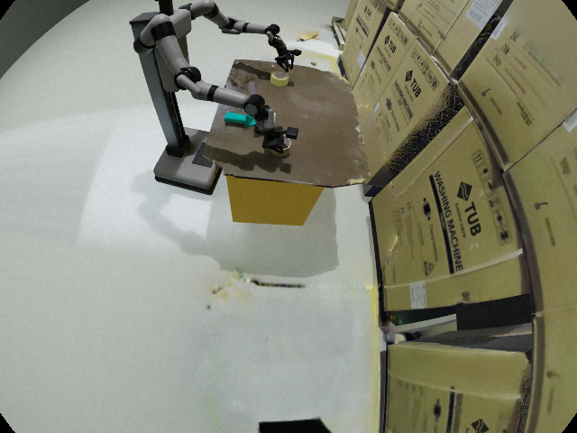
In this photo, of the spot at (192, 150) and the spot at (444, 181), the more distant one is the spot at (192, 150).
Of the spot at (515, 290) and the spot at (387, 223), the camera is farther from the spot at (387, 223).
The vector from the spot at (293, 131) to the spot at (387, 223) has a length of 37 inches.
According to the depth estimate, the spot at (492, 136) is 26 inches from the camera.
